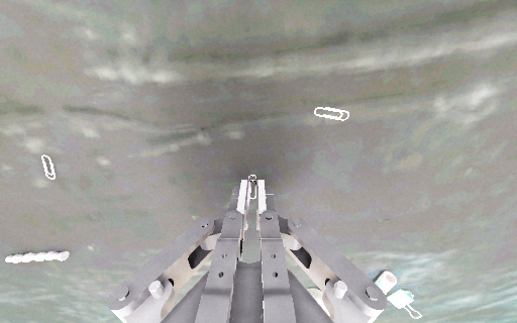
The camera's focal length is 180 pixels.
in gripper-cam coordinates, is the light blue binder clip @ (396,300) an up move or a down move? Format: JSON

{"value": "down"}

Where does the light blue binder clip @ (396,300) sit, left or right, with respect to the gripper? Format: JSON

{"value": "right"}

